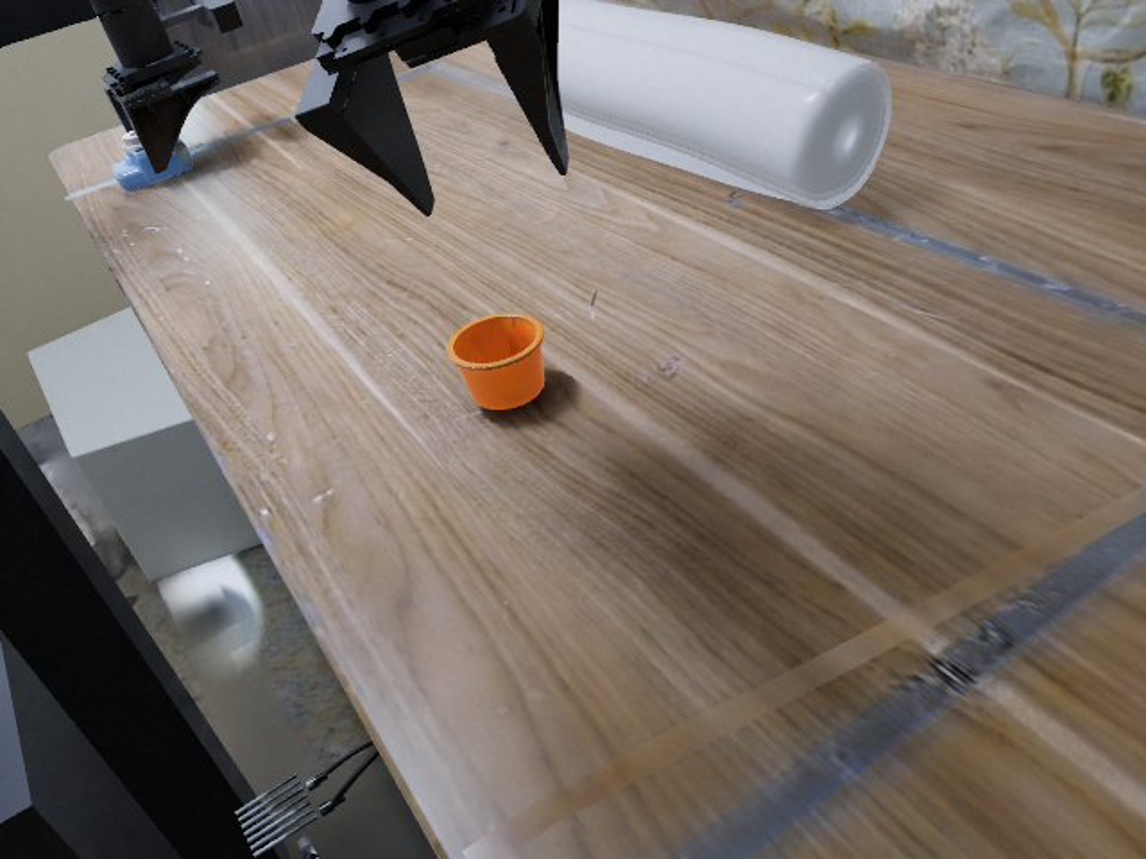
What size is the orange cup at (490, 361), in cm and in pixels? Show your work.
True size ≈ 5.6 cm
Endpoints: (451, 361), (542, 361)
Size in pixels = 542 − 451 = 91 px
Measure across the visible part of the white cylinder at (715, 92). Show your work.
True size ≈ 11.9 cm
Endpoints: (693, 173), (735, 25)
Size in pixels = √((735 − 693)² + (173 − 25)²) = 154 px
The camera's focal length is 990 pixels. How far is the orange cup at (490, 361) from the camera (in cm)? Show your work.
Depth = focal length × true size / size in pixels = 990 × 5.6 / 91 = 60.9 cm
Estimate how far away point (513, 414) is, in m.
0.618
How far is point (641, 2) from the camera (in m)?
1.288
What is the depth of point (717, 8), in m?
1.159
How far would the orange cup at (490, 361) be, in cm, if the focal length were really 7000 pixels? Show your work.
Depth = focal length × true size / size in pixels = 7000 × 5.6 / 91 = 430.8 cm
